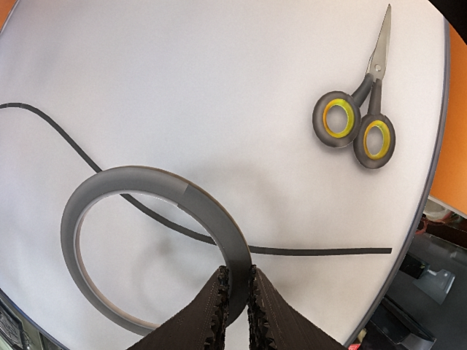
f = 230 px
<question>To get my fingers lined up with the dark grey strip seen at 388,250, which way and how far do I move sideways?
1) left: 12.4 centimetres
2) right: 12.4 centimetres</question>
<answer>2</answer>
<question>What lateral and vertical jog brings the TCP onto the line toward the scissors seen at 373,76?
1) left: 10.3 centimetres, then up: 9.7 centimetres
2) left: 10.3 centimetres, then down: 9.7 centimetres
3) right: 10.3 centimetres, then down: 9.7 centimetres
4) right: 10.3 centimetres, then up: 9.7 centimetres</question>
<answer>4</answer>
<question>Would the scissors seen at 373,76 remain out ahead of the end effector after it moves 4.1 centimetres forward?
1) Yes
2) No</question>
<answer>1</answer>
